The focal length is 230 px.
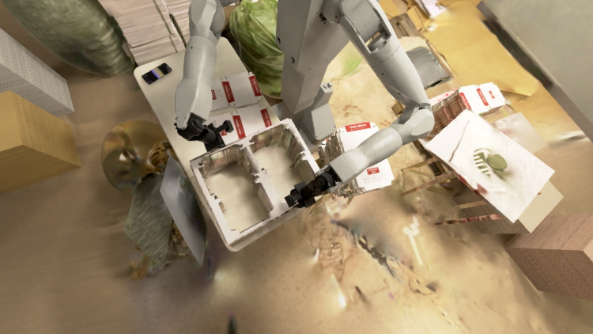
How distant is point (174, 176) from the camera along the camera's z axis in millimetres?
1108

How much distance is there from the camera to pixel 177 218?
3.673ft

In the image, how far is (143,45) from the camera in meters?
1.84

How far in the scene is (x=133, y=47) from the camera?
1.81 metres

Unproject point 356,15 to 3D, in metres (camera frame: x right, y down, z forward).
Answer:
(0.185, -0.473, 0.707)

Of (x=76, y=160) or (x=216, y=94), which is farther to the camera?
(x=76, y=160)

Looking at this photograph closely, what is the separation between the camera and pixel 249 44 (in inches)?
63.63

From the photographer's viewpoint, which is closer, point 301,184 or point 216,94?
point 301,184

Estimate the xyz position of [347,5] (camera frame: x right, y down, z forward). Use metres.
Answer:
(0.160, -0.512, 0.717)

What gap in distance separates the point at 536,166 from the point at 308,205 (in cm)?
158.5

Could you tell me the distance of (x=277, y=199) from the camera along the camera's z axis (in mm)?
1013

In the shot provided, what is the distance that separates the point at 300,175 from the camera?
1270 millimetres

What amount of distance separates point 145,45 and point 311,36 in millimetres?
1705

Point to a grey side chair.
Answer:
(177, 195)

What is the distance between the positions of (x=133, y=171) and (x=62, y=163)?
752 mm

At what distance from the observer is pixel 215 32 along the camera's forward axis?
2.779 feet

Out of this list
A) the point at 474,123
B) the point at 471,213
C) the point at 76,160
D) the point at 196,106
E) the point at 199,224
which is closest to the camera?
the point at 196,106

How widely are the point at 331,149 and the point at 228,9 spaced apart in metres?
1.57
